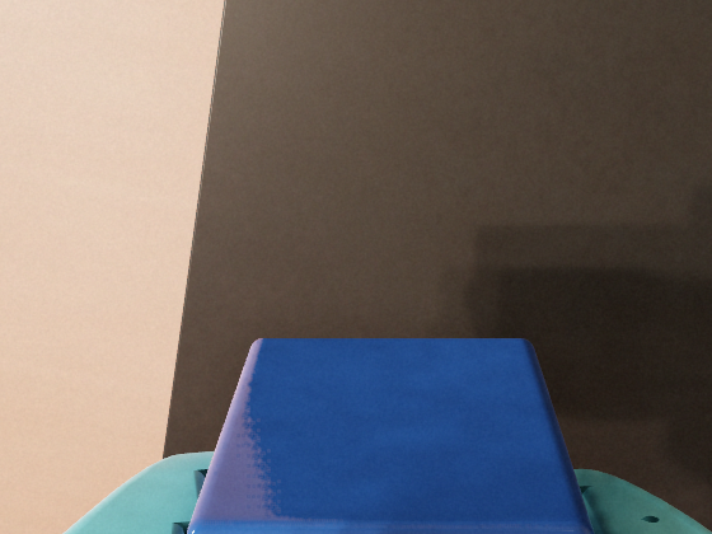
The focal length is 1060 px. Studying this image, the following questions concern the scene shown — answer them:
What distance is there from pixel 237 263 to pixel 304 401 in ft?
0.227

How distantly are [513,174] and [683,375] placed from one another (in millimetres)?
42

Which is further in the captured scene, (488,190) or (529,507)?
(488,190)

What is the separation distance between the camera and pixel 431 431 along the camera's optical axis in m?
0.086

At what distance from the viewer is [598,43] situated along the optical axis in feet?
0.483

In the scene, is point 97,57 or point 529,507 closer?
point 529,507

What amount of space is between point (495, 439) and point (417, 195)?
7.4 cm

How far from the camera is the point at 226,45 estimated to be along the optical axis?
14.9cm

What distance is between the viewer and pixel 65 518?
176 millimetres

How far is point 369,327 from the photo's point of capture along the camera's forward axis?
0.530 ft

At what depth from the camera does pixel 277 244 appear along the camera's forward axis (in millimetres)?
158

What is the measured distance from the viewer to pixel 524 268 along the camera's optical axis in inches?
6.21

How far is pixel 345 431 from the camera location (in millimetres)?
86

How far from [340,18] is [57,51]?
0.040m

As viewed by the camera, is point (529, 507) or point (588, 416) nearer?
point (529, 507)

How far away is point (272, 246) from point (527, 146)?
1.56 inches

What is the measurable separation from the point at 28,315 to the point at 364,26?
6.8cm

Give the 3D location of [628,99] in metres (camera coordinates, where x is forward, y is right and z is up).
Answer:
(0.149, 0.038, 0.023)

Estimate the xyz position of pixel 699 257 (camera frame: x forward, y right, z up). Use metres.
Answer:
(0.157, 0.051, 0.001)

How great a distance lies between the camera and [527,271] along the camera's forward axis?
0.158 metres

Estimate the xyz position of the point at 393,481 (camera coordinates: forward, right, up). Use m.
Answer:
(0.078, 0.003, -0.016)
